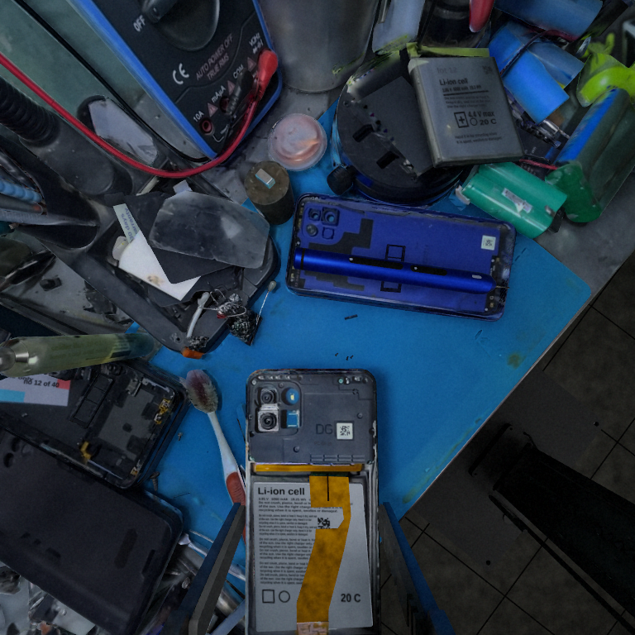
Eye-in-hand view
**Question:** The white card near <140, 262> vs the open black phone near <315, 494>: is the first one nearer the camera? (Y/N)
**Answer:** N

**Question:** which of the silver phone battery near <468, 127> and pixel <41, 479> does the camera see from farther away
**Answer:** pixel <41, 479>

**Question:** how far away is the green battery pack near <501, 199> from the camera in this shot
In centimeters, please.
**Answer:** 17.8

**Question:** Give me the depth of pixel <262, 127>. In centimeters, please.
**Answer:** 20.1

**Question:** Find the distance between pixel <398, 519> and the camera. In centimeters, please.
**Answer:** 18.9

